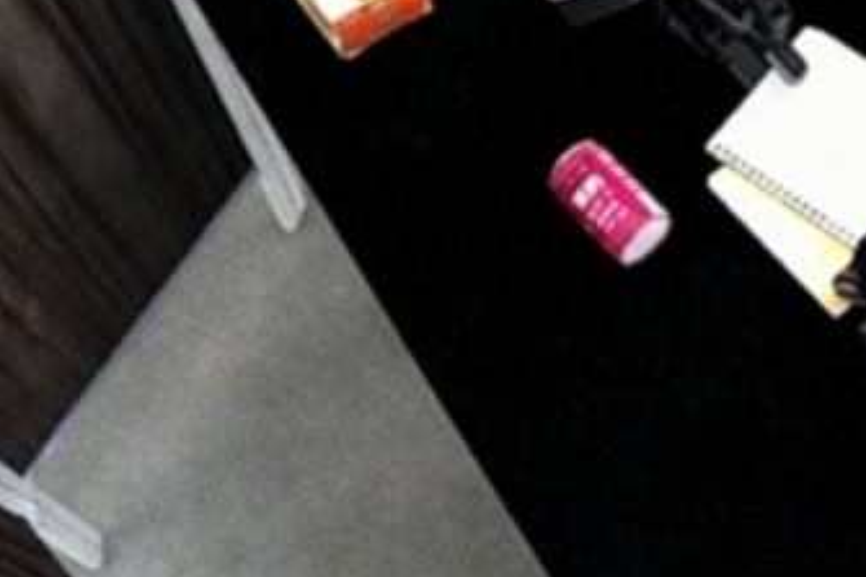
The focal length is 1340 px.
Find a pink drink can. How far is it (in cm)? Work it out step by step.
Location: (642, 223)
Opposite edges: (565, 155), (653, 249)
Size in the image = √((653 - 565)² + (249 - 155)²) = 129 px
True size ≈ 9.8 cm
Depth = focal length × true size / size in the image = 1340 × 9.8 / 129 = 101.8 cm
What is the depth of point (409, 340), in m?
1.000
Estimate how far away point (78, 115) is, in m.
1.319
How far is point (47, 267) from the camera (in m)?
1.368
